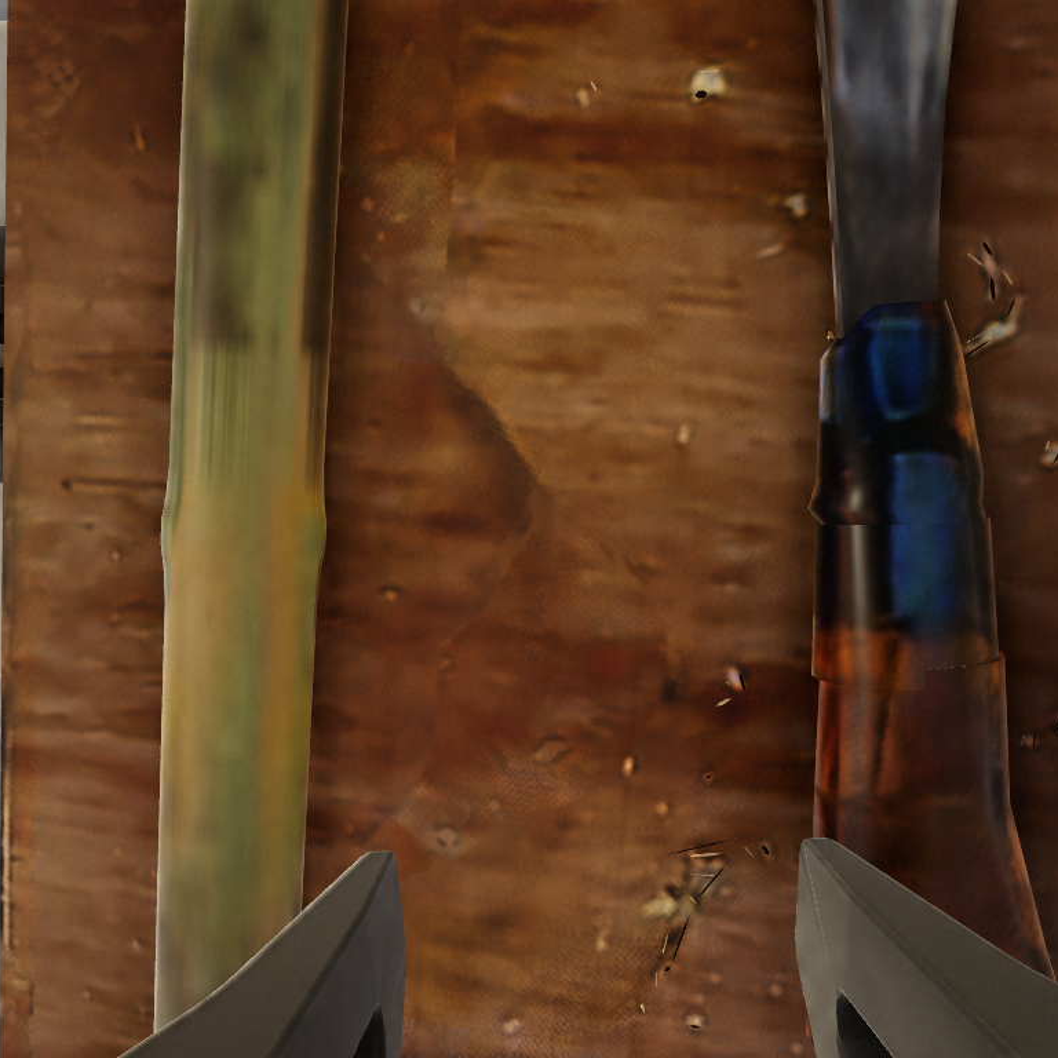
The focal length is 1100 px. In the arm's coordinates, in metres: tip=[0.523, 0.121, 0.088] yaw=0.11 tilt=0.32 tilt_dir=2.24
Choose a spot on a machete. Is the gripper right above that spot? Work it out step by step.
Machete: at (908, 776)
Spot straight below the gripper: (658, 677)
Offset right in the image ≈ 0.039 m
Offset up in the image ≈ -0.008 m
Image right, in the arm's axes = (cos(yaw), sin(yaw)) = (cos(0.11), sin(0.11)) = (0.994, 0.110)
Image up, in the arm's axes = (-sin(yaw), cos(yaw)) = (-0.110, 0.994)
Move = offset right × image right + offset up × image up = 0.039 × (0.994, 0.110) + (-0.008) × (-0.110, 0.994) = (0.040, -0.004) m
Target = tip + move = (0.523, 0.121) + (0.040, -0.004) = (0.563, 0.117) m
Length of the move = √(0.040² + (-0.004)²) = 0.040 m
Lined up (within 0.02 m)? 0.040 ≥ 0.02, so no
